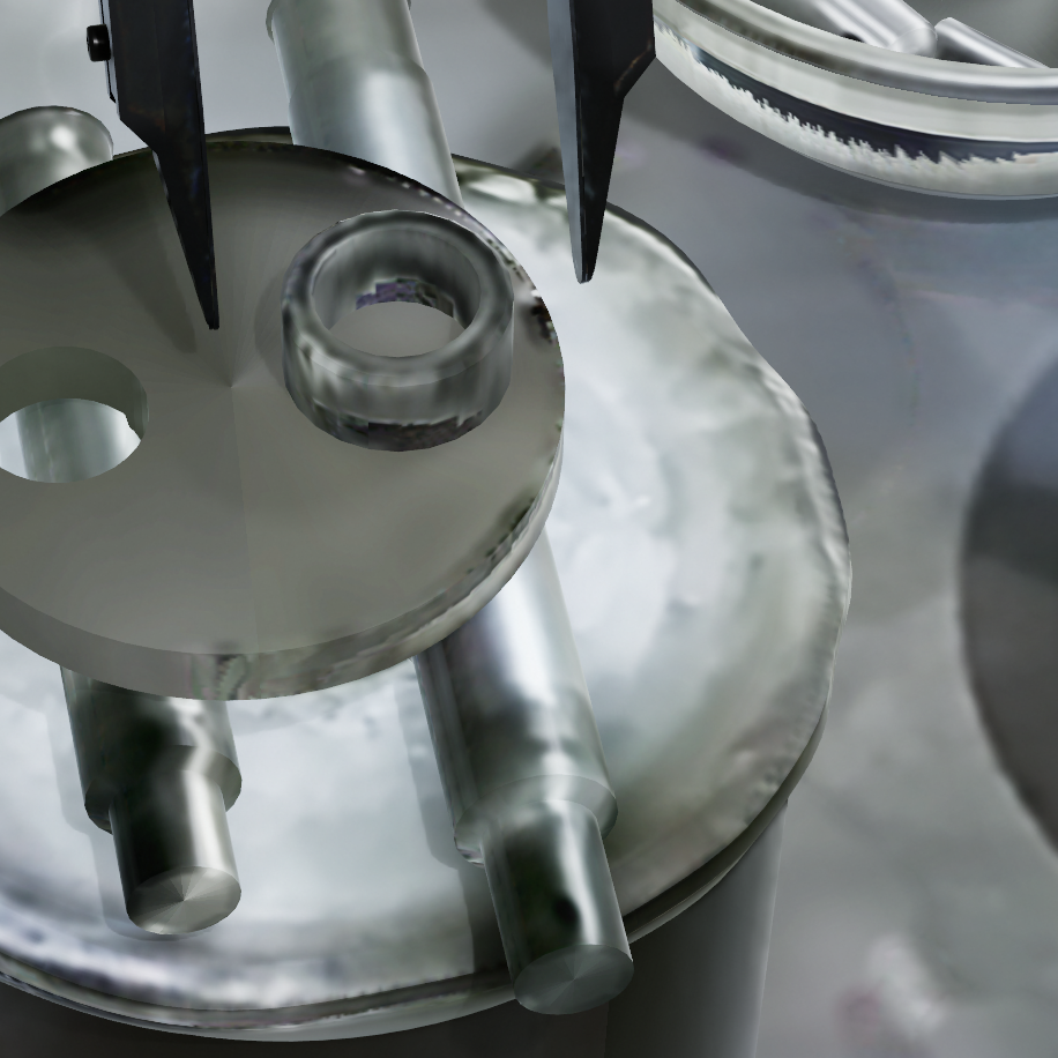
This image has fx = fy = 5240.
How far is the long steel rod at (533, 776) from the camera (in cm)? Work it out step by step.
True size: about 2.4 cm
Edges: (444, 799), (605, 758)
Apparent size = sqrt((605 - 444)^2 + (799 - 758)^2) = 166 px
Distance from the camera = focal length * true size / apparent size = 5240 * 2.4 / 166 = 75.8 cm
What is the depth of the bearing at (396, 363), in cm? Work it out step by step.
True size: about 3.7 cm
Edges: (396, 210), (396, 451)
Apparent size = 451 - 210 = 241 px
Distance from the camera = focal length * true size / apparent size = 5240 * 3.7 / 241 = 80.4 cm
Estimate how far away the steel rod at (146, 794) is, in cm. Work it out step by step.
True size: about 2.3 cm
Edges: (84, 806), (241, 778)
Apparent size = sqrt((241 - 84)^2 + (806 - 778)^2) = 159 px
Distance from the camera = focal length * true size / apparent size = 5240 * 2.3 / 159 = 75.8 cm
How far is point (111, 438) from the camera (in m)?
0.781
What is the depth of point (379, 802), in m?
0.768
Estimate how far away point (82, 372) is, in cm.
77.9
